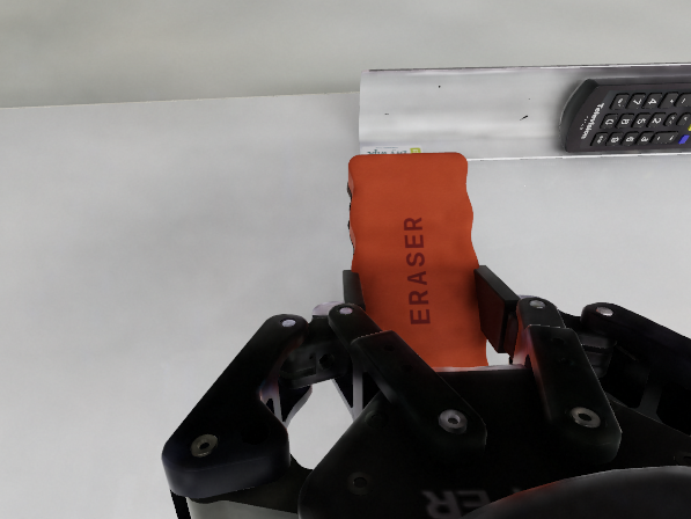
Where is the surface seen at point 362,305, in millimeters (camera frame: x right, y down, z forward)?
(6, 16, 134)

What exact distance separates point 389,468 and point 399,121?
0.274 metres

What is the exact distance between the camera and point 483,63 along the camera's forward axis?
1.376 ft

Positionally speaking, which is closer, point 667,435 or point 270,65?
point 667,435

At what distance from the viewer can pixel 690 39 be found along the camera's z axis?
0.451 m

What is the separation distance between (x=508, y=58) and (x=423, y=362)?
0.444 m

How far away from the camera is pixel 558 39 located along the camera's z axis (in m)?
0.448

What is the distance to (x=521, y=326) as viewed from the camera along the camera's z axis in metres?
0.117

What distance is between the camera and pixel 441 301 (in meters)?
0.159

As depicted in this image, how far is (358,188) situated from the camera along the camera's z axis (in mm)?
172

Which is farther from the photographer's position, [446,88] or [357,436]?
[446,88]

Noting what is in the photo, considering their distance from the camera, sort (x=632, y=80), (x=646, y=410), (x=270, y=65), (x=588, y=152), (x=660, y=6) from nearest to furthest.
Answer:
(x=646, y=410), (x=632, y=80), (x=588, y=152), (x=270, y=65), (x=660, y=6)

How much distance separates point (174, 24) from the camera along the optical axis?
0.458 m

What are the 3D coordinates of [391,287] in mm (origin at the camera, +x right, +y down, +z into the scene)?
(19, 12, 160)

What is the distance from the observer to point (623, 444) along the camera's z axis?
0.248ft

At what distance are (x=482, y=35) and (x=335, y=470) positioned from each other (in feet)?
1.678

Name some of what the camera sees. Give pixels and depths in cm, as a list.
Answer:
- black remote control (688,109): 27.3 cm
